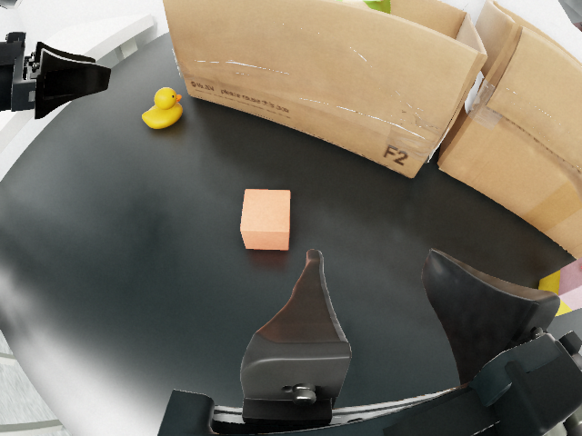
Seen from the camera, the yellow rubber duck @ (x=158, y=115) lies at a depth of 26.9 cm.
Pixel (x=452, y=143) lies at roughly 22.3 cm from the camera.
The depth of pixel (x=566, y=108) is 11.0 cm.
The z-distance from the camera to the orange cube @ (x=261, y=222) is 18.2 cm.
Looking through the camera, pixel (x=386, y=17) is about 13.1 cm away.
